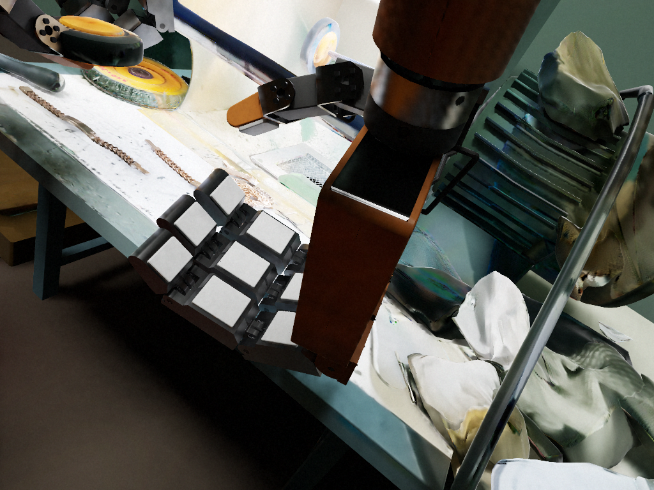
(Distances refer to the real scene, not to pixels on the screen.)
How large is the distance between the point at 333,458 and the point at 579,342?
12.43 inches

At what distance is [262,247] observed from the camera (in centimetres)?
31.9

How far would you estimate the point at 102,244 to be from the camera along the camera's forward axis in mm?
760

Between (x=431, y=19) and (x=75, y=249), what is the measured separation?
77.7cm

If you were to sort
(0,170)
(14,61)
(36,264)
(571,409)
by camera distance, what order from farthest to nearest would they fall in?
(0,170) → (36,264) → (14,61) → (571,409)

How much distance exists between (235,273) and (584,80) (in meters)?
0.378

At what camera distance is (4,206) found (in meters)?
0.762

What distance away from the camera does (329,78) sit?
25.2 centimetres

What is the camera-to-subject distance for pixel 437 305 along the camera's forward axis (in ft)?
1.411

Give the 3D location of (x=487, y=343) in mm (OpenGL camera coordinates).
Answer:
(163, -100, -406)

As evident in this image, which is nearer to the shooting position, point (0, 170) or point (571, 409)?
point (571, 409)

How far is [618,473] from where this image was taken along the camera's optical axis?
13.50 inches

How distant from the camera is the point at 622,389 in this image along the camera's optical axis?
0.386 meters

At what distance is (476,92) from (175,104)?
0.537m

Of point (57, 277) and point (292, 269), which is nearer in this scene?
point (292, 269)

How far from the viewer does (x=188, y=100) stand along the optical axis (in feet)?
1.926

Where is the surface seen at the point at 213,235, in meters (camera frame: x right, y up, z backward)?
(-0.090, 0.008, -0.317)
